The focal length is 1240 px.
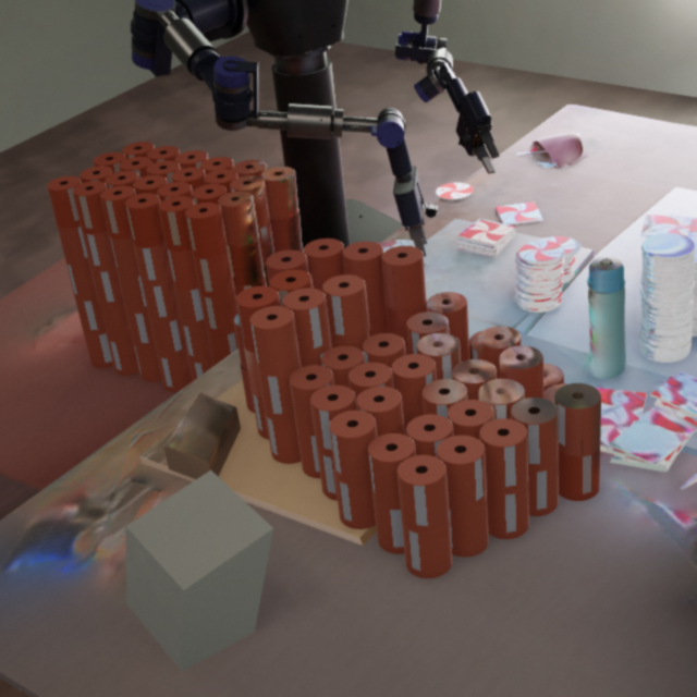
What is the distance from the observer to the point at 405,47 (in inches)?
141.14

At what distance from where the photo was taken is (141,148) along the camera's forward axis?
3071 millimetres

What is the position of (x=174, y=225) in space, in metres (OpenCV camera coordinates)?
(-0.386, -0.272, 2.757)

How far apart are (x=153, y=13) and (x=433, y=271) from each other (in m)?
0.877

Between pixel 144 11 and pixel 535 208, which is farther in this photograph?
pixel 535 208

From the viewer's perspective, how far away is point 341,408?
2123 millimetres

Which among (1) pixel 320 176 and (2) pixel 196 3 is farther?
(1) pixel 320 176

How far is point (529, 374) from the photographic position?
2211mm

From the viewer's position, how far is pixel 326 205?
11.264 feet

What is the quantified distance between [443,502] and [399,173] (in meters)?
1.010

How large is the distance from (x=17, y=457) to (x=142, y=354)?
15.40 inches

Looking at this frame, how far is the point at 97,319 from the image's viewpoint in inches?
121.38

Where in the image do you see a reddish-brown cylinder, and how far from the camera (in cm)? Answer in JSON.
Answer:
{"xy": [208, 237], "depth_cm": 272.1}

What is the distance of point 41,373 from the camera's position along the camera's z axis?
317.1cm

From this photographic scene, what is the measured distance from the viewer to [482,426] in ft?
6.801

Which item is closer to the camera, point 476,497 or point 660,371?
point 476,497

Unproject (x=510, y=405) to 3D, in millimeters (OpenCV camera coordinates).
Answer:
(277, 98, 2124)

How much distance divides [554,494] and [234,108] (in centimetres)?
108.4
